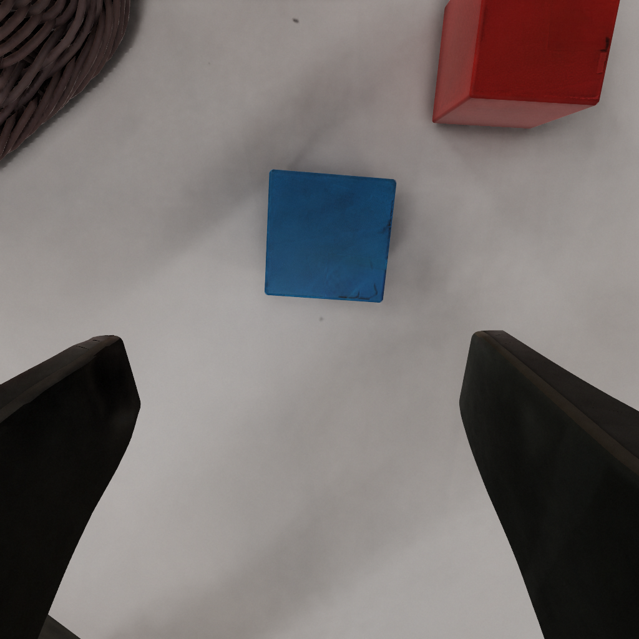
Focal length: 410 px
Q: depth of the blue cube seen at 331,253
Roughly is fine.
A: It's about 17 centimetres away.
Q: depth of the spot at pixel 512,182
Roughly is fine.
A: It's about 21 centimetres away.
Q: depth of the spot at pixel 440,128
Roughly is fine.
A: It's about 20 centimetres away.
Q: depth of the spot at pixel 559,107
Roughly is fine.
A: It's about 16 centimetres away.
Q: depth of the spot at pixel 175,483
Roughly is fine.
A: It's about 25 centimetres away.
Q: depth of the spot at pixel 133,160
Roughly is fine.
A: It's about 20 centimetres away.
